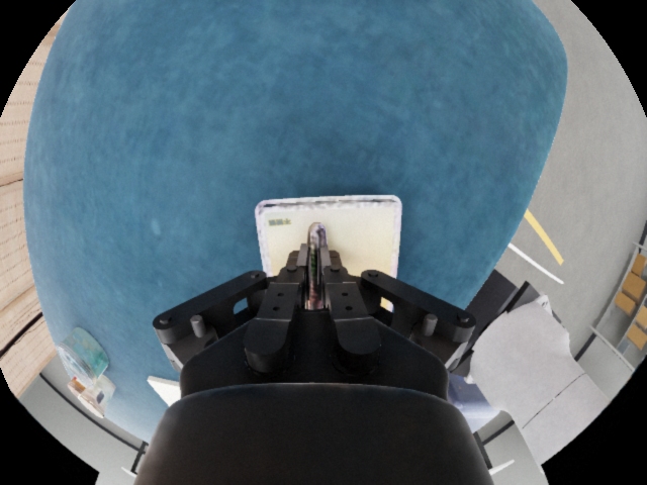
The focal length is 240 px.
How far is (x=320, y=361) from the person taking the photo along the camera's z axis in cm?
6.4

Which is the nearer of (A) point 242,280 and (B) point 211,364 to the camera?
(B) point 211,364

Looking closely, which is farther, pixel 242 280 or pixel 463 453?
pixel 242 280

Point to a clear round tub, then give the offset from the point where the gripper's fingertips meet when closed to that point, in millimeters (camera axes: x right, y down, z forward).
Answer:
(89, 349), offset (-404, 175, 87)

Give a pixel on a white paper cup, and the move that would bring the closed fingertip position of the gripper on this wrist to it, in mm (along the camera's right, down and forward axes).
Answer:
[105,392], offset (-464, 312, 129)

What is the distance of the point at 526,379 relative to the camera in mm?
172

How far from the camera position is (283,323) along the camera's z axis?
6.8 cm

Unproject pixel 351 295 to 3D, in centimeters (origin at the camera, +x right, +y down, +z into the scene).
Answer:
(1.0, 2.0, 8.7)

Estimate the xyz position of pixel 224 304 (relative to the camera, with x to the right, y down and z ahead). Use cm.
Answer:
(-4.1, 2.6, 9.1)

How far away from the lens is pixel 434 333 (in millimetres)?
81

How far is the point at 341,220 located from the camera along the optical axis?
15.5 cm

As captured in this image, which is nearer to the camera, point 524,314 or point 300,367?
point 300,367

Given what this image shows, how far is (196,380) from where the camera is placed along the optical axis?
5.3 centimetres

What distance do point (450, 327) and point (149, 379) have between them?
0.45m

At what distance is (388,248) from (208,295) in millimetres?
120

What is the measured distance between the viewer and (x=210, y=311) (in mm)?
85

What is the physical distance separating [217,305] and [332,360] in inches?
2.06

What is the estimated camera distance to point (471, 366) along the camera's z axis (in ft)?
0.90

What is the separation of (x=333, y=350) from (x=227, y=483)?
5.4 centimetres
